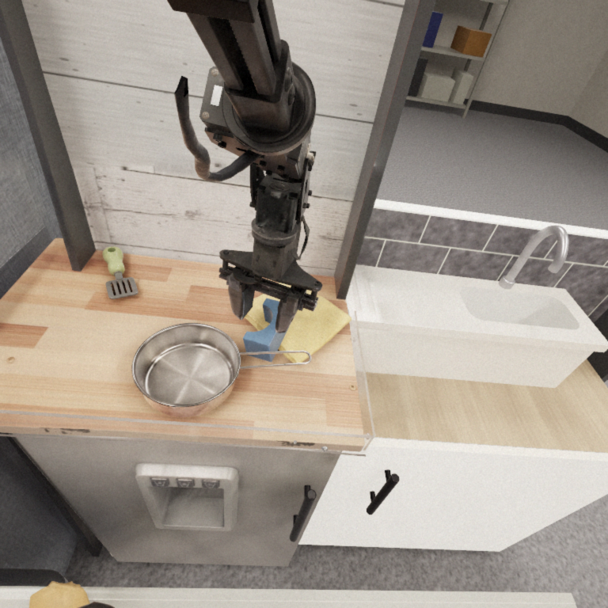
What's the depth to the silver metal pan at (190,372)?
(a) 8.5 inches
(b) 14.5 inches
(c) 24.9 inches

b

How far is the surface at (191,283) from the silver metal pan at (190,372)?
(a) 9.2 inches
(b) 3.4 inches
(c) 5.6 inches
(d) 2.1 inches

c

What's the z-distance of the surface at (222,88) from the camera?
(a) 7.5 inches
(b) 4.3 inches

a

